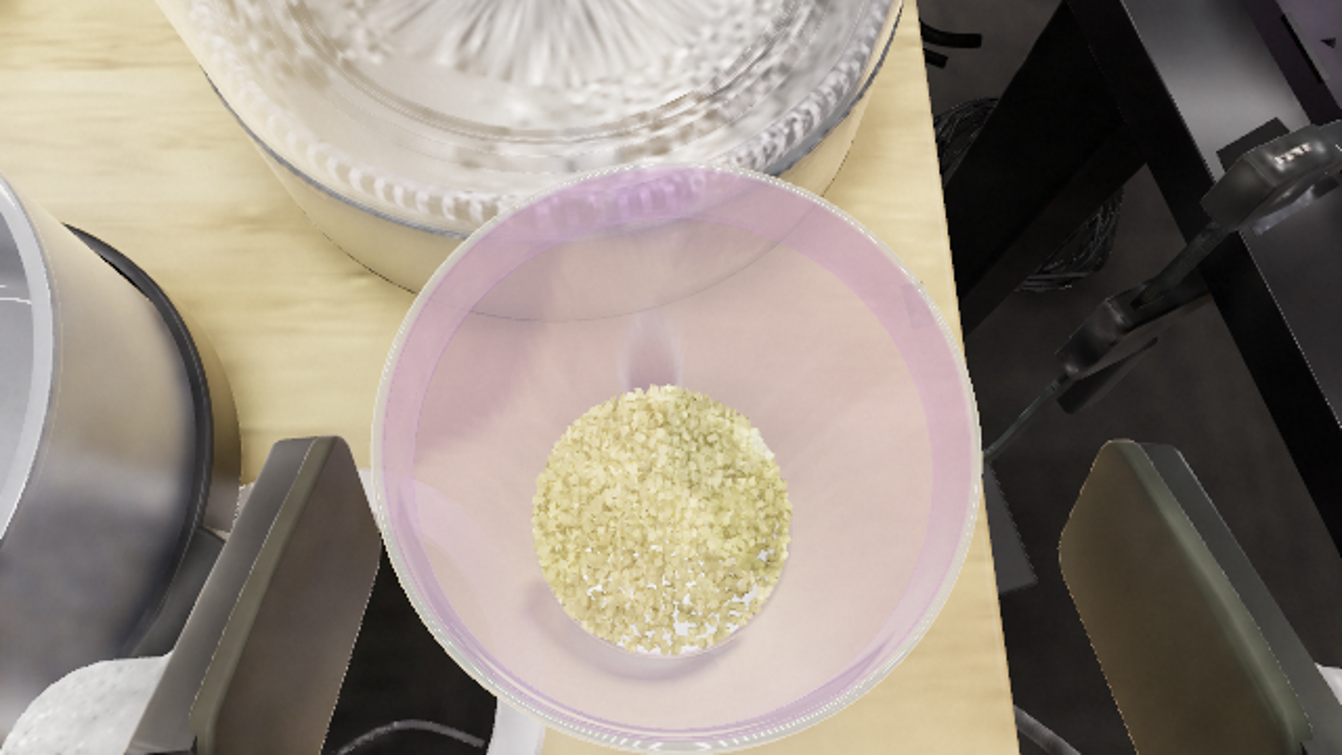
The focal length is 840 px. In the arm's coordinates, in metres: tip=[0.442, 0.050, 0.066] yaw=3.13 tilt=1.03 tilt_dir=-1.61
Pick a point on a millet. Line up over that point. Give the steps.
Millet: at (728, 525)
Spot straight below the gripper: (687, 505)
Offset right in the image ≈ 0.008 m
Offset up in the image ≈ -0.004 m
Image right, in the arm's axes = (cos(yaw), sin(yaw)) = (cos(3.13), sin(3.13)) = (-1.000, 0.012)
Image up, in the arm's axes = (-sin(yaw), cos(yaw)) = (-0.012, -1.000)
Move = offset right × image right + offset up × image up = 0.008 × (-1.000, 0.012) + (-0.004) × (-0.012, -1.000) = (-0.008, 0.004) m
New position = tip + move = (0.442, 0.050) + (-0.008, 0.004) = (0.434, 0.054) m
Length of the move = √((-0.008)² + 0.004²) = 0.009 m
Lined up already (within 0.02 m)? 0.009 < 0.02, so yes
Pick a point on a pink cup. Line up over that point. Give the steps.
Pink cup: at (491, 353)
Spot straight below the gripper: (687, 505)
Offset right in the image ≈ -0.033 m
Offset up in the image ≈ 0.016 m
Image right, in the arm's axes = (cos(yaw), sin(yaw)) = (cos(3.13), sin(3.13)) = (-1.000, 0.012)
Image up, in the arm's axes = (-sin(yaw), cos(yaw)) = (-0.012, -1.000)
Move = offset right × image right + offset up × image up = -0.033 × (-1.000, 0.012) + 0.016 × (-0.012, -1.000) = (0.033, -0.016) m
New position = tip + move = (0.442, 0.050) + (0.033, -0.016) = (0.475, 0.034) m
Length of the move = √(0.033² + (-0.016)²) = 0.037 m
Lined up already (within 0.02 m)? 0.037 ≥ 0.02, so no
